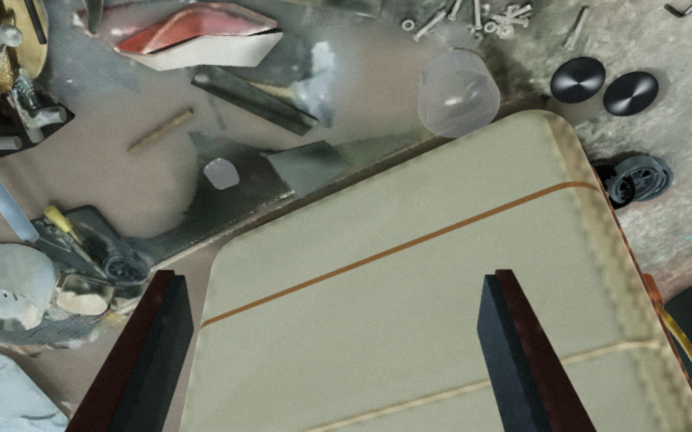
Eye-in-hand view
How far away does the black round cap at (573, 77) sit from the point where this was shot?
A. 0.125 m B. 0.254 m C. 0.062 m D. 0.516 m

D

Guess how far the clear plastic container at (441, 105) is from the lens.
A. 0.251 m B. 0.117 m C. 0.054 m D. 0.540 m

D

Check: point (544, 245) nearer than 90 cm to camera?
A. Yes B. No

A

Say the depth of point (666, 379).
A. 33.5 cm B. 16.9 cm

A

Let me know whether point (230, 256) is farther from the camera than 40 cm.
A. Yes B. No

A

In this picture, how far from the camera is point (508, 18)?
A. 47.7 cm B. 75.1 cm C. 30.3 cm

A

